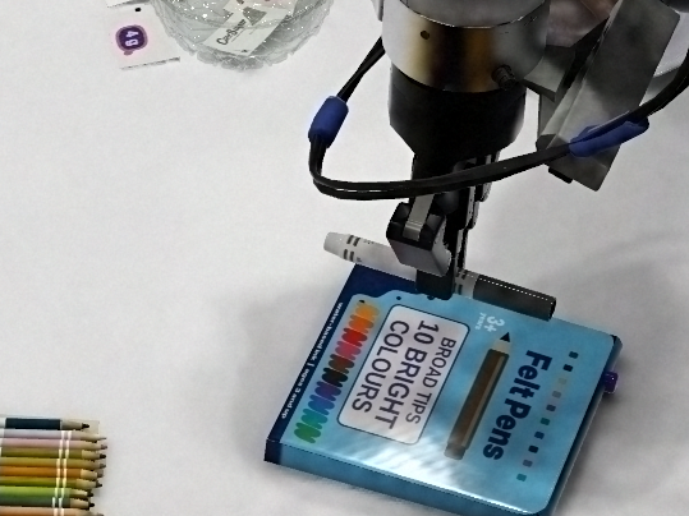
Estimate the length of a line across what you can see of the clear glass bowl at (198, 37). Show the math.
Physical span ~ 10.1 cm
Edge pixels: (163, 28), (319, 32)
Span in the image = sqrt((319 - 163)**2 + (32 - 28)**2) = 156 px
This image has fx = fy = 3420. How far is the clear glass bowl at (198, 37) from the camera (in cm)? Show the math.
Distance = focal length * physical span / span in the image = 3420 * 10.1 / 156 = 221.4 cm
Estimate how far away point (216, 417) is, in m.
2.010
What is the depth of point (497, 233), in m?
2.117
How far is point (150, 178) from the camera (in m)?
2.155
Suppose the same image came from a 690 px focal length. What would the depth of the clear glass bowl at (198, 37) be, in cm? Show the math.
Distance = focal length * physical span / span in the image = 690 * 10.1 / 156 = 44.7 cm
